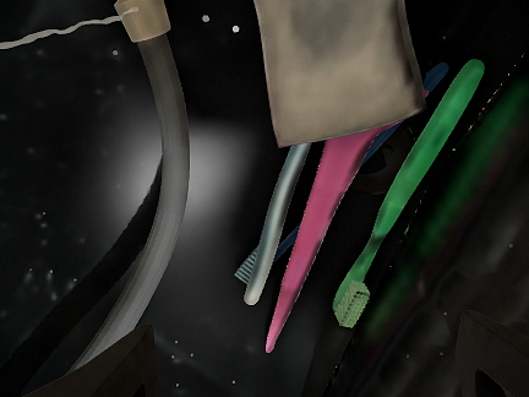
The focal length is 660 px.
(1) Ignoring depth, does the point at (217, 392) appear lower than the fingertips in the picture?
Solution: yes
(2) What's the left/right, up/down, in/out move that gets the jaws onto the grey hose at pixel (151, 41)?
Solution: 0.072 m left, then 0.020 m up, then 0.237 m forward
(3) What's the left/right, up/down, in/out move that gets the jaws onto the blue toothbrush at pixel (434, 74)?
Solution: 0.082 m right, then 0.004 m up, then 0.233 m forward
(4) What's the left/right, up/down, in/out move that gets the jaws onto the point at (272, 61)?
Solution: 0.006 m left, then 0.014 m up, then 0.218 m forward
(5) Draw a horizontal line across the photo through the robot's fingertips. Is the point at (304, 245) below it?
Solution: no
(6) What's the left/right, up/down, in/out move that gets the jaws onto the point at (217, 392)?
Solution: 0.042 m left, then 0.205 m down, then 0.214 m forward
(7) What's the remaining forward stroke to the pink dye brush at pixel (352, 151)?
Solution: 0.231 m
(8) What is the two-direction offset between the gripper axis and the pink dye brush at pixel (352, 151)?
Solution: 0.040 m right, then 0.041 m down
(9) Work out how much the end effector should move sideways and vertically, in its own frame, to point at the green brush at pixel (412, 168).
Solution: 0.074 m right, then 0.049 m down
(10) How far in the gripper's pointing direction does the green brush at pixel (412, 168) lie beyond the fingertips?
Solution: 0.226 m
